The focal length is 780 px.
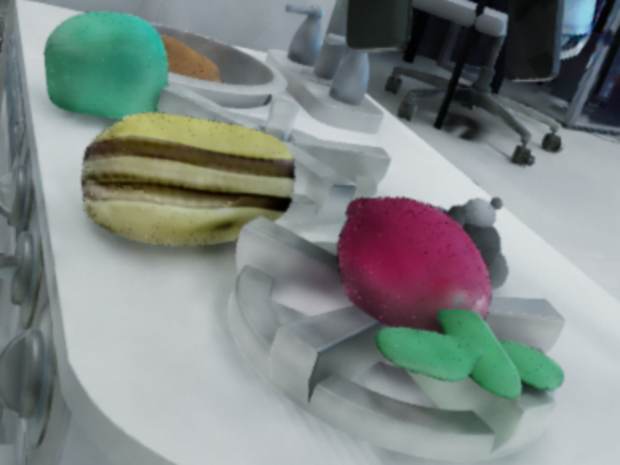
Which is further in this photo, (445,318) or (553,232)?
(553,232)

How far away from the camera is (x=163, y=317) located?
0.937 ft

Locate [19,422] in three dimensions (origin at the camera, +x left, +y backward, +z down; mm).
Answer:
(129, -358, 84)

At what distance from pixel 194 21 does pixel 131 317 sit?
1.592 feet

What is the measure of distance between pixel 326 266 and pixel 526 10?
12.7 centimetres

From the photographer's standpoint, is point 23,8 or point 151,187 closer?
point 151,187

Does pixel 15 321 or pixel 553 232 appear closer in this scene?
pixel 15 321

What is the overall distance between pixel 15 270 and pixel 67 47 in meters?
0.134

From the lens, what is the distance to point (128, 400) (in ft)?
0.787

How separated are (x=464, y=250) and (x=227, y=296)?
0.096 m

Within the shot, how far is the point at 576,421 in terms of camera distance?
0.992 feet

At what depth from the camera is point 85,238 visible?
320 mm

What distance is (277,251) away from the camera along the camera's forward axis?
1.016ft

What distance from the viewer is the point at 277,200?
0.337m

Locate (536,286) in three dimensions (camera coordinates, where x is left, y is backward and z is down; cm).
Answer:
(-12.2, -41.4, 2.9)

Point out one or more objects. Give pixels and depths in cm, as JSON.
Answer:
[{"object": "green plushie", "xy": [127, 50], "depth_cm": 43.1}, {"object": "pink beet plushie", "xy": [414, 285], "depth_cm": 26.8}, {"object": "yellow plushie", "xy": [226, 189], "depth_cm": 32.6}, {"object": "stove knob", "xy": [26, 390], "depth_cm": 29.7}, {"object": "tap knob", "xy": [349, 77], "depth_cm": 58.5}]

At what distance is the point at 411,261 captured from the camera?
10.61 inches

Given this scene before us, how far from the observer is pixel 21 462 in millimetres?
339
